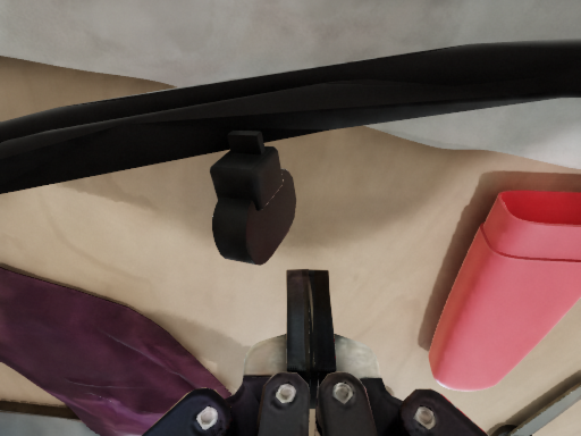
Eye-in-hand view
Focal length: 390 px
Prompt: How much is the distance from the red case seen at (503, 301) to the spot at (253, 417)?
Response: 10.1 cm

Prompt: Work out how far the spot at (19, 9) is from the spot at (329, 203).
Response: 10.3 cm

Prompt: Looking at this photo, is the spot at (232, 294) or the red case seen at (503, 301) farther from where the picture was taken?
Response: The spot at (232, 294)

Prompt: Pick the nearer of the spot at (19, 9) and the spot at (329, 203).
Response: The spot at (19, 9)

